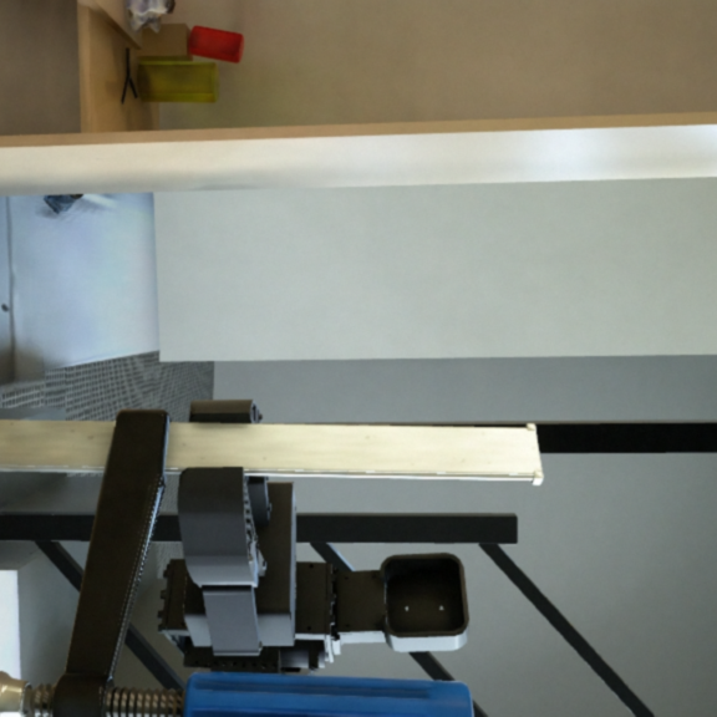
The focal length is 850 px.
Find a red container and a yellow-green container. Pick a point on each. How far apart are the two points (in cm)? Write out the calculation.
Red container: pixel (230, 44), depth ≈ 153.1 cm
Yellow-green container: pixel (203, 89), depth ≈ 153.8 cm
Offset across the image ≈ 9.3 cm
Depth offset = 153.8 - 153.1 = 0.7 cm
Straight-line distance = √(offset across the image² + depth offset²) = √(9.3² + 0.7²) = 9.3 cm
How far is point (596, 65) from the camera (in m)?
1.63
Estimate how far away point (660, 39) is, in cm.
162.1
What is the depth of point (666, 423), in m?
1.36
